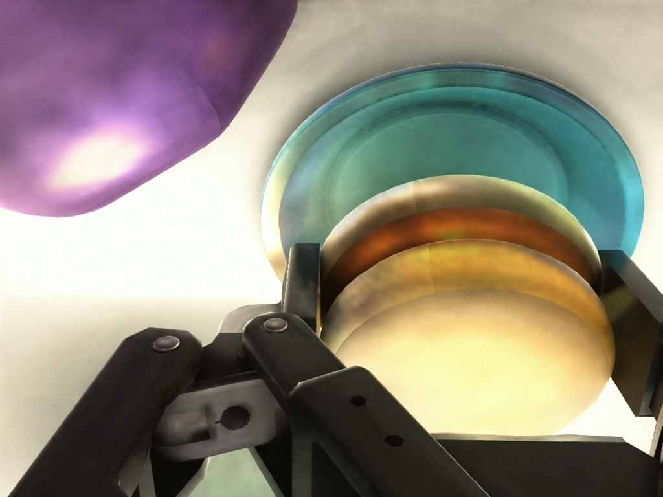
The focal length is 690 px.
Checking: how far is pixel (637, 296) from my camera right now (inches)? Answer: 5.5 inches
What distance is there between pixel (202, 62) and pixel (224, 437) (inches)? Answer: 2.5 inches
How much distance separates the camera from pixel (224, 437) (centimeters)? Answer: 12.1 centimeters
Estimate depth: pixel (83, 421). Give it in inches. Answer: 3.8 inches
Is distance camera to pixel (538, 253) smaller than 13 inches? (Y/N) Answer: Y
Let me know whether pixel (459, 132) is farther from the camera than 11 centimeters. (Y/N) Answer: Y
